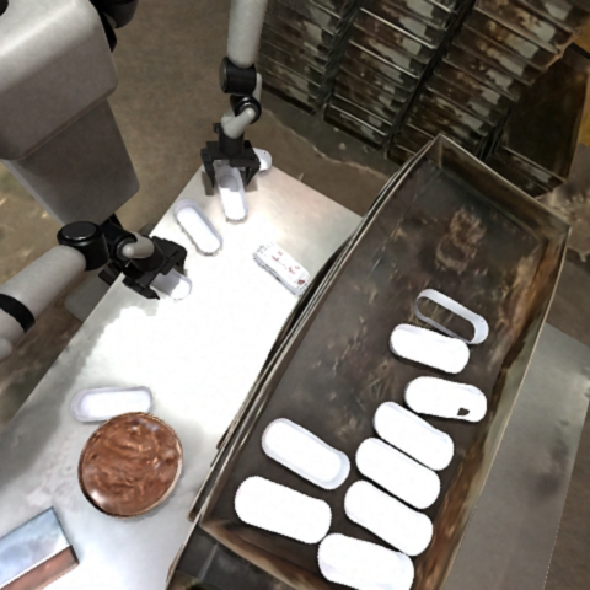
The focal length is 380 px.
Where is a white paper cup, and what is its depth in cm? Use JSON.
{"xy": [231, 177], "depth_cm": 99.0}
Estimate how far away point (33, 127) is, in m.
0.458
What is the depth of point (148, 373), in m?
0.822
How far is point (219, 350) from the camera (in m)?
0.864
